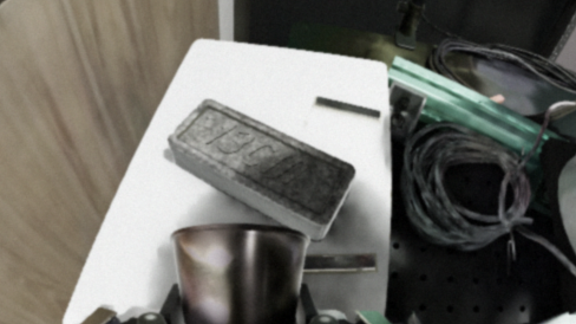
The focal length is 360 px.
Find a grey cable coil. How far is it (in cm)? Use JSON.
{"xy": [457, 228], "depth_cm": 25.1}
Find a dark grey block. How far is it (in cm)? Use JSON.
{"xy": [289, 175], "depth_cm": 23.0}
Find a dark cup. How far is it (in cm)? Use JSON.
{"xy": [220, 266], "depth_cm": 14.6}
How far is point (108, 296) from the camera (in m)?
0.202
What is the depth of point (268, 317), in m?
0.140
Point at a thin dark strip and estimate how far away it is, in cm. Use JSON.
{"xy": [371, 265], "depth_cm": 20.9}
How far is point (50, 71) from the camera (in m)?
0.377
